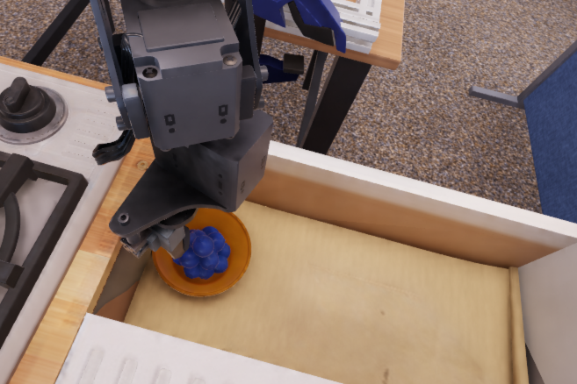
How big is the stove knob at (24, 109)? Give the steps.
True size ~ 3.3 cm
Edges: (3, 90), (43, 127)
Size in pixels = sqrt((43 - 3)**2 + (127 - 90)**2) = 54 px
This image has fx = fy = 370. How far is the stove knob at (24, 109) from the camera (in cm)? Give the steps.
Depth = focal length * true size / size in pixels = 370 * 3.3 / 54 = 22.6 cm
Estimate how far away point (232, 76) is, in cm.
10.4
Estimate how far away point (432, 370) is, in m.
0.306
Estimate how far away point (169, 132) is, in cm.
11.6
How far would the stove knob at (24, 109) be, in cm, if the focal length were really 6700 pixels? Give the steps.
Depth = focal length * true size / size in pixels = 6700 * 3.3 / 54 = 409.4 cm
